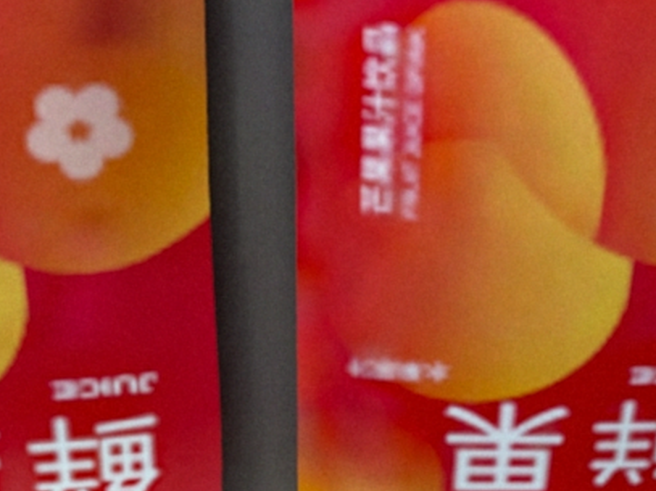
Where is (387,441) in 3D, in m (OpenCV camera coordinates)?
(0.008, 0.028, 0.179)

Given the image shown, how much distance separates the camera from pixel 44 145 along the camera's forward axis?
15.5 cm

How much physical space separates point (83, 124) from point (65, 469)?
5.0 cm

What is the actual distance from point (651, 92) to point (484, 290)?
33 mm

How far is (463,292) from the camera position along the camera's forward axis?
16.5 cm

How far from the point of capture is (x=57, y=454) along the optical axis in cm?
17.4

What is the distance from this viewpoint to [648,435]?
177 millimetres

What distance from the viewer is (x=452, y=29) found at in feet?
0.492

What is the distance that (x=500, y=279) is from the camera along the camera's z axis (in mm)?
164

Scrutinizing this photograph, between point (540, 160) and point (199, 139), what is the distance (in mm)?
43

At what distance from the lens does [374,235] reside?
16.4 centimetres

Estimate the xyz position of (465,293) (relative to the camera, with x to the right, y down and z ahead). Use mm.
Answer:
(18, 6, 166)

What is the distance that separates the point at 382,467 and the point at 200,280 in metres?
0.039

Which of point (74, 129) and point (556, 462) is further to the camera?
point (556, 462)

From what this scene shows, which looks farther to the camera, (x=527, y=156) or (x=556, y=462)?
(x=556, y=462)

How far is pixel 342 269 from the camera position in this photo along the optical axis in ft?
0.550
